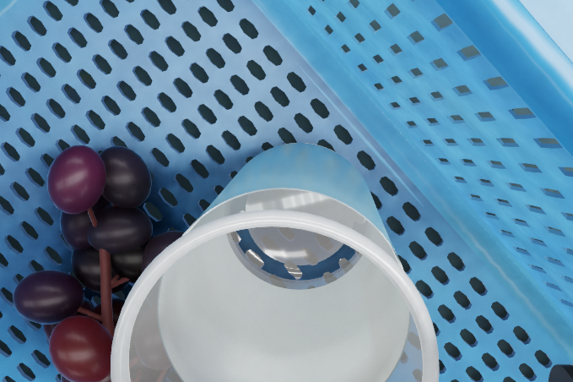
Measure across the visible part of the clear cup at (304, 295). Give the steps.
Actual size ≈ 4.6 cm
Endpoints: (128, 295), (421, 295)
Apparent size = 421 − 128 = 293 px
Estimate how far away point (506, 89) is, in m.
0.10
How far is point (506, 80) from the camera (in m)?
0.10
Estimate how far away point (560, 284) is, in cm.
16.8
